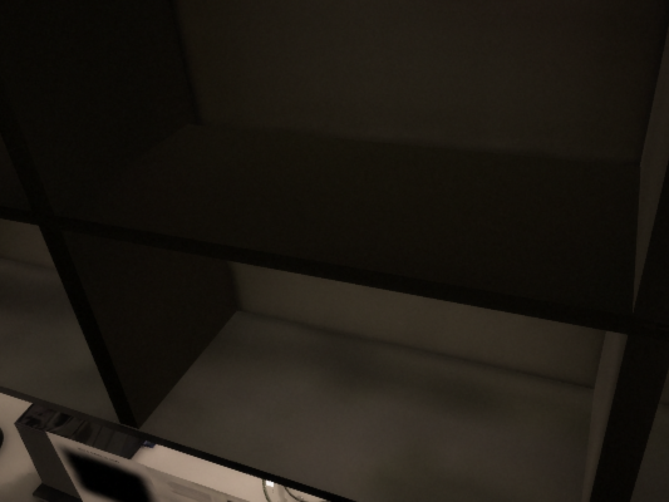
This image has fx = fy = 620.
<question>Say which is nearer to the lens: the spot at pixel (424,476) or the spot at pixel (347,357). Answer in a sentence.</question>
<answer>From the camera's viewpoint, the closer of the spot at pixel (424,476) and the spot at pixel (347,357) is the spot at pixel (424,476).</answer>
<question>Estimate the distance between the camera and the spot at pixel (193,67). Round it. Answer in a sentence.</question>
<answer>The z-distance from the camera to the spot at pixel (193,67) is 82cm.</answer>
<question>At what distance from the camera does the spot at pixel (256,319) appear? Round it. Answer in a sentence.</question>
<answer>The spot at pixel (256,319) is at a depth of 103cm.</answer>
<question>Quick one: depth of the spot at pixel (645,117)? Round it. Answer in a sentence.</question>
<answer>The depth at the spot at pixel (645,117) is 63cm.</answer>
<question>From this vantage point, how far off is the spot at pixel (481,413)? Round it. Answer in a sentence.</question>
<answer>The range from the camera to the spot at pixel (481,413) is 82cm.</answer>
<question>Please tell me the depth of the spot at pixel (393,336) as seen from the camera. Round it. Answer in a sentence.</question>
<answer>The distance between the camera and the spot at pixel (393,336) comes out to 94cm.</answer>
<question>Next, the distance between the spot at pixel (393,336) and the spot at pixel (347,357). Round it. Answer in a sentence.</question>
<answer>The direct distance between the spot at pixel (393,336) and the spot at pixel (347,357) works out to 8cm.</answer>
<question>Estimate the distance that separates the spot at pixel (193,67) and the spot at pixel (424,476). Round it. Answer in a sentence.</question>
<answer>In the real scene, the spot at pixel (193,67) and the spot at pixel (424,476) are separated by 59cm, point to point.</answer>
